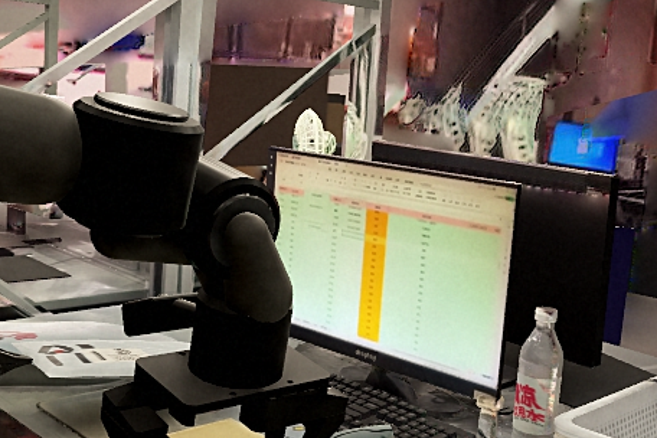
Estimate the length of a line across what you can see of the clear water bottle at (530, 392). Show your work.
Physical size ≈ 6.1 cm
Edges: (515, 391), (558, 396)
Size in pixels = √((558 - 515)² + (396 - 391)²) = 43 px
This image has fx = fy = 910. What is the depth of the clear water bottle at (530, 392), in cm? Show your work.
Distance from the camera = focal length × physical size / size in pixels = 910 × 6.1 / 43 = 129.1 cm
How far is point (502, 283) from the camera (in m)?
1.325
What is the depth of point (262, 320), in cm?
51.8
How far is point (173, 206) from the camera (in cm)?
45.1
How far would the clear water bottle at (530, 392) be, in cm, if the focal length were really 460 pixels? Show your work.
Distance from the camera = focal length × physical size / size in pixels = 460 × 6.1 / 43 = 65.3 cm
